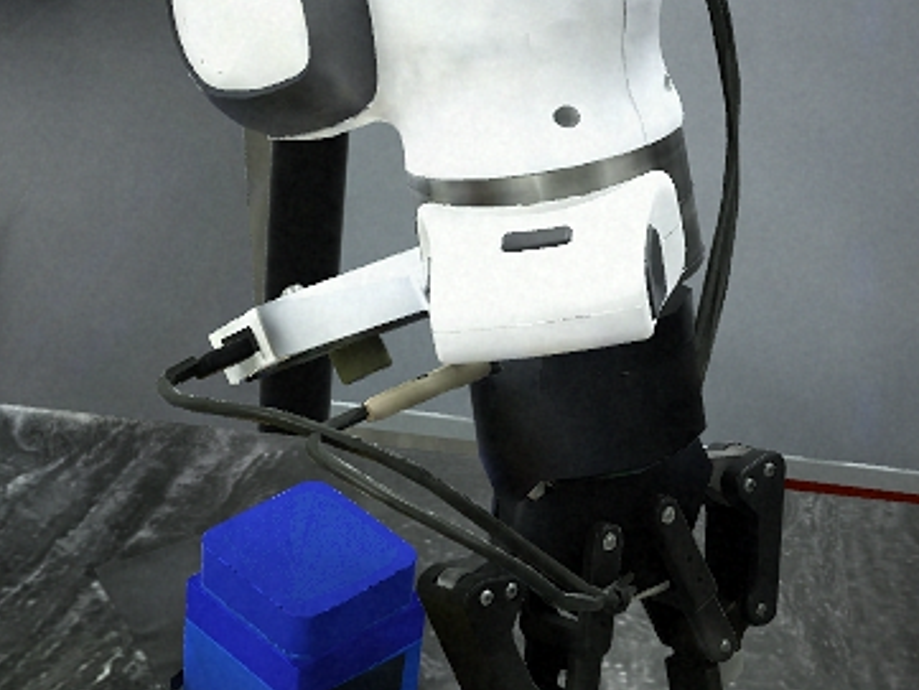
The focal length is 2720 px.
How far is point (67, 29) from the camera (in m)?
1.796
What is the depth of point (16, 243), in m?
1.586
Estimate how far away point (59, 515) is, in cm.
112.0
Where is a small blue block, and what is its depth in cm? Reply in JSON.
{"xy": [306, 541], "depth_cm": 99.0}
